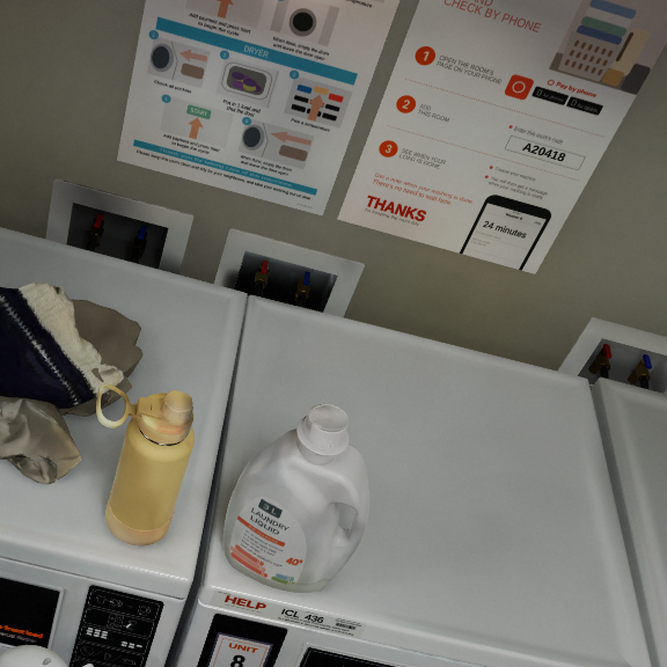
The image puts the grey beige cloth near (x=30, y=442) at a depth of 1.46 metres.
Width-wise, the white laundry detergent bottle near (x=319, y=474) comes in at 0.18 metres.
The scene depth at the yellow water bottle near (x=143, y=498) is 1.34 metres.
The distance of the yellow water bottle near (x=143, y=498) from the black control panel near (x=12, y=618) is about 0.30 metres.
